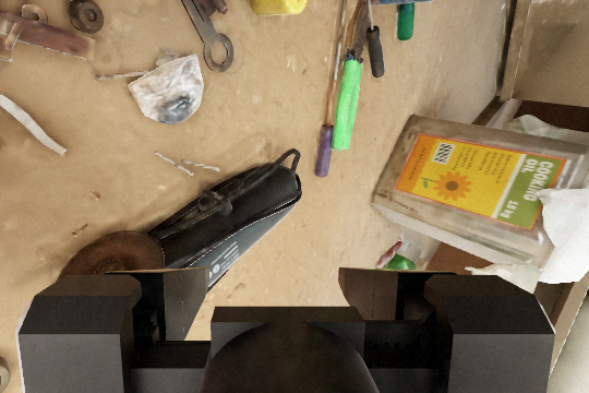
### How far across, left or right, is the black angle grinder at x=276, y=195 from the jaws, in m?
right by 0.010 metres

### sideways offset the purple handled screwdriver at x=325, y=143 vs gripper
In m, please.
right by 0.096 metres

### Looking at this frame, should the TCP go left to align with the spot at x=53, y=253?
yes

### Estimate how much forward motion is left before the fingertips draw even with the purple handled screwdriver at x=325, y=143. In m, please.
0.321 metres

